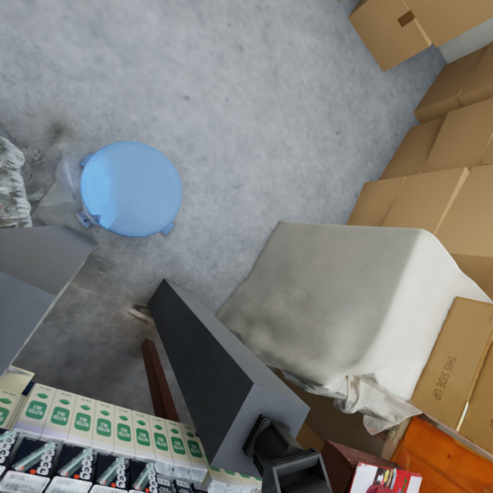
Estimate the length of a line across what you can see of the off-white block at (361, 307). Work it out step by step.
Real span ≈ 85.6 cm
Edge pixels: (265, 244), (430, 353)
Span in the image = √((430 − 265)² + (353 − 244)²) = 198 px
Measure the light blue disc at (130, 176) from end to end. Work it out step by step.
Real span ≈ 32.0 cm
Edge pixels: (126, 236), (133, 141)
Span in the image = √((133 − 126)² + (236 − 141)²) = 95 px
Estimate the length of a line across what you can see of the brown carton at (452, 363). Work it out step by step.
Real span ≈ 39.9 cm
Edge pixels: (441, 425), (464, 297)
Span in the image = √((464 − 441)² + (425 − 297)²) = 130 px
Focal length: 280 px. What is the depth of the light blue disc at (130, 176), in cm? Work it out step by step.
Depth = focal length × real span ÷ span in the image = 280 × 32.0 ÷ 95 = 94.3 cm
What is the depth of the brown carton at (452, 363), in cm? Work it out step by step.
Depth = focal length × real span ÷ span in the image = 280 × 39.9 ÷ 130 = 85.9 cm
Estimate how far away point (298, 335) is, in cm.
100.8
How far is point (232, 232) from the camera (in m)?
1.479
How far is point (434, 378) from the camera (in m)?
0.874
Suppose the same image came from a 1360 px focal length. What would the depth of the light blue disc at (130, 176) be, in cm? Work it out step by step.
Depth = focal length × real span ÷ span in the image = 1360 × 32.0 ÷ 95 = 458.1 cm
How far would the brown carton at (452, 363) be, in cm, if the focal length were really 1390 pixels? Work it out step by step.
Depth = focal length × real span ÷ span in the image = 1390 × 39.9 ÷ 130 = 426.6 cm
